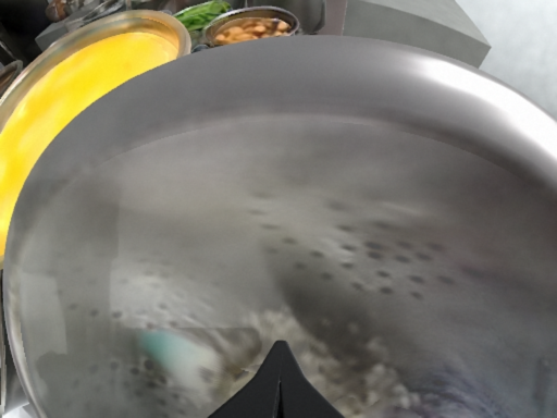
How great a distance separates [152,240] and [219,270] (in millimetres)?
34

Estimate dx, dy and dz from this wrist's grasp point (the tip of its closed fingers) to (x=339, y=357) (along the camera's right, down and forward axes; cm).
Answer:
(2.9, 1.3, 1.2)

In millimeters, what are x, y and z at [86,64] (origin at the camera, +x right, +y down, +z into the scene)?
(-140, -105, 129)

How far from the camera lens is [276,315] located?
0.11m

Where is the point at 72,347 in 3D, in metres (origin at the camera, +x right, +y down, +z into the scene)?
(-0.097, 0.065, 0.081)

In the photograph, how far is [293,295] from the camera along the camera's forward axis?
10.8 centimetres

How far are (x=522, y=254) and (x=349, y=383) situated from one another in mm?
109

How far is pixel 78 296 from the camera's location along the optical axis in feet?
0.26

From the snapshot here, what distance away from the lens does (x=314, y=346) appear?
0.11m

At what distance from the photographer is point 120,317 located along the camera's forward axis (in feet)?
0.33

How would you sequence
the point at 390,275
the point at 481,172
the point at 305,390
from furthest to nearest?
the point at 390,275 > the point at 305,390 > the point at 481,172

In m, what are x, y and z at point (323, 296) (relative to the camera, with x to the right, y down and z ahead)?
(0.019, 0.038, 0.105)

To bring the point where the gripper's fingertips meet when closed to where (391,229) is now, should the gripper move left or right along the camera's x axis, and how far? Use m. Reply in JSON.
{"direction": "right", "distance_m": 0.027}

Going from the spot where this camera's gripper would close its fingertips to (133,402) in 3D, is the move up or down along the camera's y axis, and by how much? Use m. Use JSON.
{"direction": "down", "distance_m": 0.053}

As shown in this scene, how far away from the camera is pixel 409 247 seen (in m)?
0.06

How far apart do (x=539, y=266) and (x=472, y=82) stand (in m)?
0.04

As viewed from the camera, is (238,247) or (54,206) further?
(238,247)

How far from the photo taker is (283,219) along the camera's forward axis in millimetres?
72

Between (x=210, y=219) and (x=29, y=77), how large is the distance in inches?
9.00

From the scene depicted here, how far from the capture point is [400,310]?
9.2 centimetres

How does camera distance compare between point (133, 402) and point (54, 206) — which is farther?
point (133, 402)

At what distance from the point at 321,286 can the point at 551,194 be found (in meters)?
0.09

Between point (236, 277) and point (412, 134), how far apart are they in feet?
0.30

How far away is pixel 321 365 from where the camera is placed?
111 millimetres

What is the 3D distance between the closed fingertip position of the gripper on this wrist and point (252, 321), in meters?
0.02

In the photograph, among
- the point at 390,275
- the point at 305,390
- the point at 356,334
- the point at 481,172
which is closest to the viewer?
the point at 481,172

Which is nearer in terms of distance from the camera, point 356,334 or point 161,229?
point 161,229
